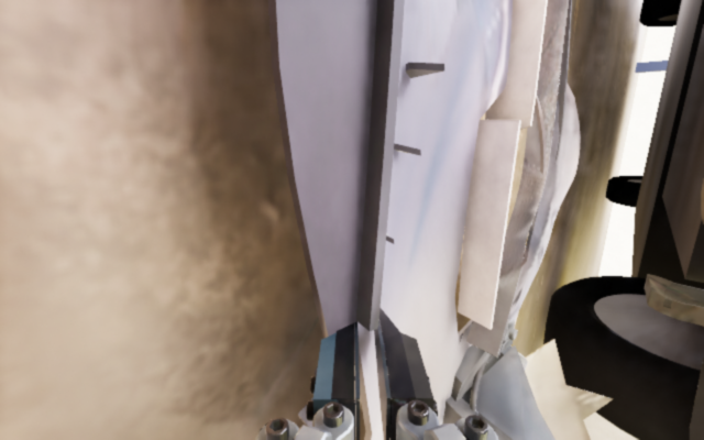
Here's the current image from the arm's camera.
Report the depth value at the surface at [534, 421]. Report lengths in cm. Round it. Approximately 32 cm
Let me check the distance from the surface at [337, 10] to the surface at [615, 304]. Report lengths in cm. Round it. Approximately 126 cm
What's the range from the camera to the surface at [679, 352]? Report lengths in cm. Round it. Approximately 81 cm
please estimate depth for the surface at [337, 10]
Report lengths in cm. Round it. Approximately 10 cm
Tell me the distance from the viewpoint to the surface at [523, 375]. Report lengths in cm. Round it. Approximately 33 cm
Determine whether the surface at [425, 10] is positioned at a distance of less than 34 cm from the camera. Yep
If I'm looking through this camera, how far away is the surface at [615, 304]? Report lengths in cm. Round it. Approximately 103 cm
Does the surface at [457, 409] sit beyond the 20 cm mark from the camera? Yep
